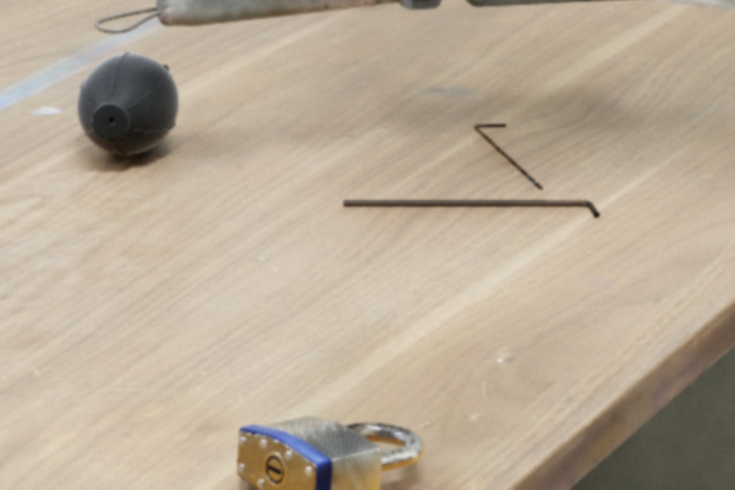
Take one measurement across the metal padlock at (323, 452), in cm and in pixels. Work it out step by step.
True size ≈ 7.8 cm
Endpoints: (237, 452), (422, 452)
Size in pixels = 422 - 237 = 185 px
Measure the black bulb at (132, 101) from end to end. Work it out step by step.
True size ≈ 5.6 cm
Endpoints: (79, 120), (176, 87)
Size in pixels = √((176 - 79)² + (120 - 87)²) = 102 px
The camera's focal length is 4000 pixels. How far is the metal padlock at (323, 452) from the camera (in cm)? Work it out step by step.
Distance = focal length × true size / size in pixels = 4000 × 7.8 / 185 = 168.6 cm
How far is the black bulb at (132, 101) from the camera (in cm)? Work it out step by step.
Distance = focal length × true size / size in pixels = 4000 × 5.6 / 102 = 219.6 cm
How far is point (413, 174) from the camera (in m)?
2.099
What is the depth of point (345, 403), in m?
1.757
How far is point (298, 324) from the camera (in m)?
1.858
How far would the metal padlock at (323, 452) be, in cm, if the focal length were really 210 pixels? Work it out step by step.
Distance = focal length × true size / size in pixels = 210 × 7.8 / 185 = 8.9 cm
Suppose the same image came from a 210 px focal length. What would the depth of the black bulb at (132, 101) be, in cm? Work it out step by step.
Distance = focal length × true size / size in pixels = 210 × 5.6 / 102 = 11.5 cm
